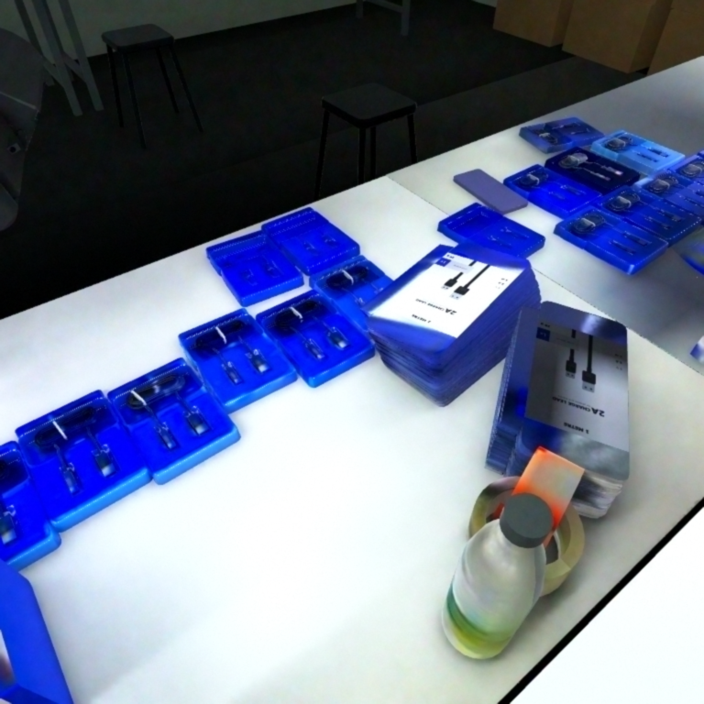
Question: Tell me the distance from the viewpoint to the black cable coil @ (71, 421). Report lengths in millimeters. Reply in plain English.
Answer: The black cable coil @ (71, 421) has a depth from the camera of 616 mm.

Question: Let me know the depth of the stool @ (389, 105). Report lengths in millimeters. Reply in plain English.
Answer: The stool @ (389, 105) sits 1966 mm from the camera.

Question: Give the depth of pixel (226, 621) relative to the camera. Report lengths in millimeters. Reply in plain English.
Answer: Pixel (226, 621) is at a depth of 477 mm.

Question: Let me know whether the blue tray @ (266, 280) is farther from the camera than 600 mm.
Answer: Yes

